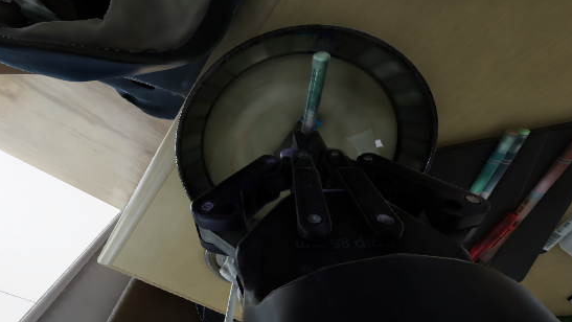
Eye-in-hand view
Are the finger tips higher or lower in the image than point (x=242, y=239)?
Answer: Higher.
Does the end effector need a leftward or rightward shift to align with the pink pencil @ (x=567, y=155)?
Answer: right
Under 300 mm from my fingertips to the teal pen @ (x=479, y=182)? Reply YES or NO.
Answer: YES.
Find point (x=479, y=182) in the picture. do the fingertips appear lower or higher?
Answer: Higher.
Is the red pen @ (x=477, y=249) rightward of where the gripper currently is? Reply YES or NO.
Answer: YES.
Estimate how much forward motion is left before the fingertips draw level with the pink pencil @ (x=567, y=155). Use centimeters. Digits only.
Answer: 1.8
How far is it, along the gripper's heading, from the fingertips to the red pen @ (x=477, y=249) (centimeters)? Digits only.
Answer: 1.4
